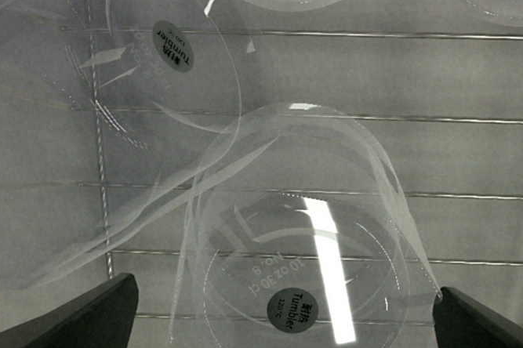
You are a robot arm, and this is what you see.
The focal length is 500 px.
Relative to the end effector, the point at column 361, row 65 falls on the right.
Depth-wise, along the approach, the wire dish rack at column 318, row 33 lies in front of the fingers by 91 millimeters.
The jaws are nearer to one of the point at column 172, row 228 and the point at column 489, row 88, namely the point at column 172, row 228.
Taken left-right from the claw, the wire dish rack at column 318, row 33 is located 9 millimeters right.
